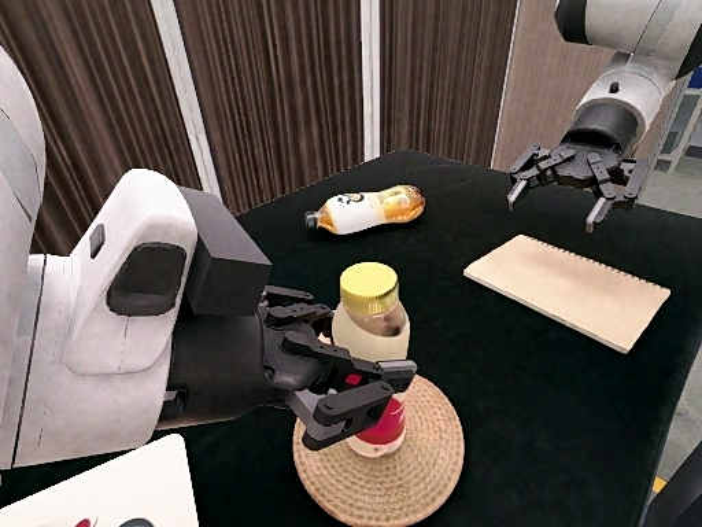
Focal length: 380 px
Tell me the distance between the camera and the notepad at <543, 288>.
Depth: 519 mm.

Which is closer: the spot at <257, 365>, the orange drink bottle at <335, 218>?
The spot at <257, 365> is the nearer one.

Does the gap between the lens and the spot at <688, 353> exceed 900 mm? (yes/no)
No.

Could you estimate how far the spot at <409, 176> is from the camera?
Its depth is about 902 mm.

